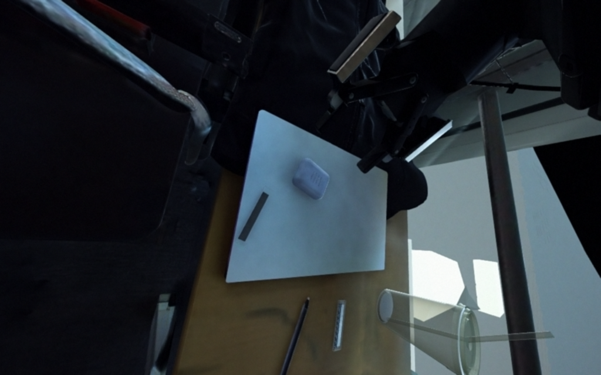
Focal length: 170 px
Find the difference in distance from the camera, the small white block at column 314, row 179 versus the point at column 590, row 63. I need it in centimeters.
12.0
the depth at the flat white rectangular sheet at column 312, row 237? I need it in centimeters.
24.4
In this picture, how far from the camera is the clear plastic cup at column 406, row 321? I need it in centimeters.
28.5
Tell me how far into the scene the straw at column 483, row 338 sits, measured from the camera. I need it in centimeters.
24.4
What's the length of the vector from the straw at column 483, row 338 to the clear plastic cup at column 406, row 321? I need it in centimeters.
9.3
